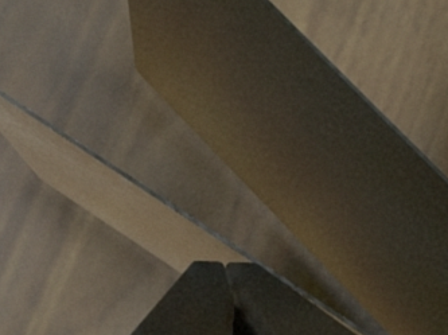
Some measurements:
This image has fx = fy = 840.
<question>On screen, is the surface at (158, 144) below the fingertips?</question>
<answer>No.</answer>
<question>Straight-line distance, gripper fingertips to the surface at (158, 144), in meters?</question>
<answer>The fingertips are 0.126 m from the surface at (158, 144).</answer>
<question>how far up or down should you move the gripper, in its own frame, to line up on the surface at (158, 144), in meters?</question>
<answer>In the gripper's frame, the vertical correction needed to align with the surface at (158, 144) is 0.021 m down.</answer>
